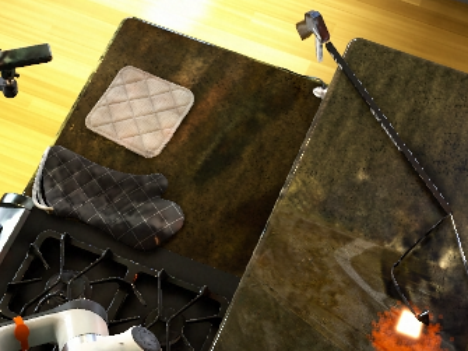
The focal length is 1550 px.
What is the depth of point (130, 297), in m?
3.349
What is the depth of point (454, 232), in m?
3.270
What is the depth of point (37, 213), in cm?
346.3
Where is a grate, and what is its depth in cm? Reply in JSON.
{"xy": [28, 260], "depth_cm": 336.4}
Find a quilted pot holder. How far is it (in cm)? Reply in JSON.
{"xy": [139, 125], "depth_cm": 359.6}
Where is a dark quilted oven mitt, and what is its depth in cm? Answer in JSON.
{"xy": [83, 190], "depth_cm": 347.0}
